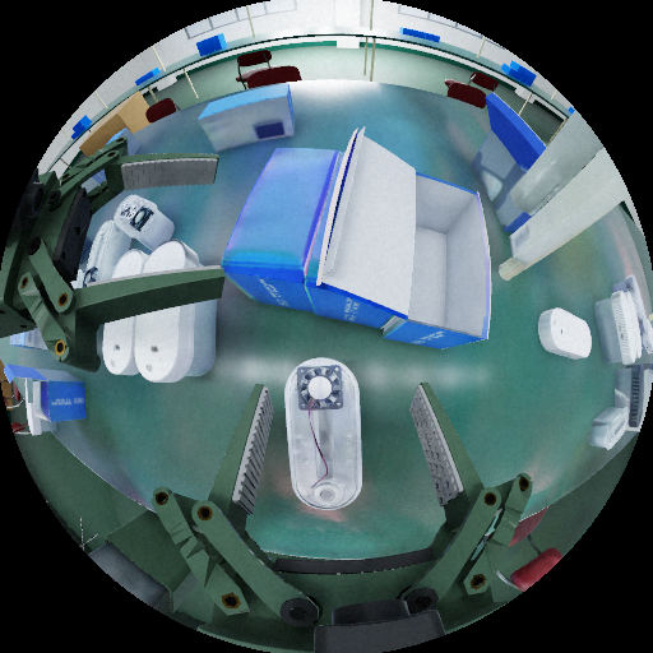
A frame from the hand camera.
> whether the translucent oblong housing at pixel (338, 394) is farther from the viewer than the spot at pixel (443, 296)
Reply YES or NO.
NO
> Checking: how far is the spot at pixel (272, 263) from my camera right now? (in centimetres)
18.5 centimetres
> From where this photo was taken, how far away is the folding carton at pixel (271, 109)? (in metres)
0.274 metres
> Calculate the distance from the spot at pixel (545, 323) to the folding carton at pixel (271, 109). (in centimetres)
60.2 centimetres
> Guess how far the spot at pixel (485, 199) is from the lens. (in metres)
0.308 metres
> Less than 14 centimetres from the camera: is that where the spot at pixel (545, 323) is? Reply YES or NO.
NO
